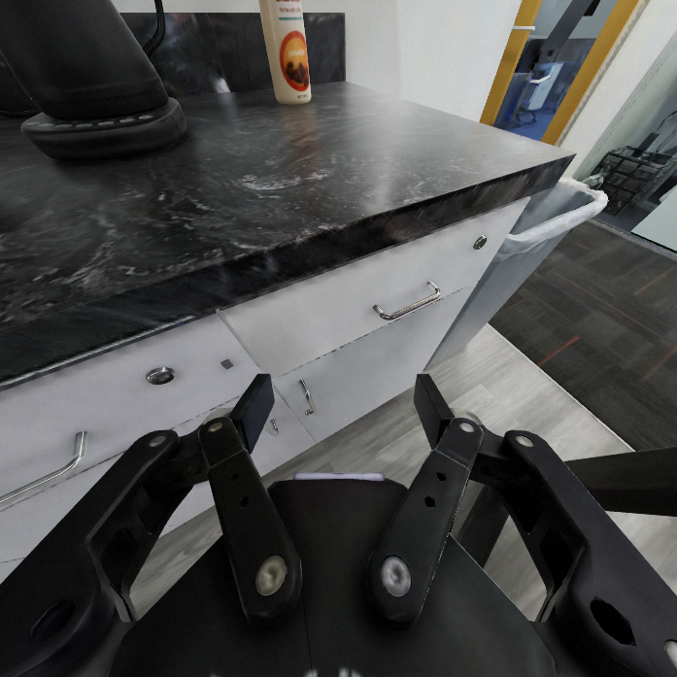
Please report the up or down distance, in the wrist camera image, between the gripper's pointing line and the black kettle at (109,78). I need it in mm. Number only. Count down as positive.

-248

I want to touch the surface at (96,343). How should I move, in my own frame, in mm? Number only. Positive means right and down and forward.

[-175, -15, 18]

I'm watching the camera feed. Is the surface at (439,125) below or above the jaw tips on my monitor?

above

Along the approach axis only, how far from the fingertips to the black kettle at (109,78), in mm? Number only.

215

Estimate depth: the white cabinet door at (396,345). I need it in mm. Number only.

482

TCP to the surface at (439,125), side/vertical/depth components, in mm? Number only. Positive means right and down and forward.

[145, -249, 327]

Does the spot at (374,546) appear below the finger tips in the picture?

yes

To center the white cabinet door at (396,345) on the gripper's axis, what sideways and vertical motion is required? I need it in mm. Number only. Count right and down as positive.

[106, 126]

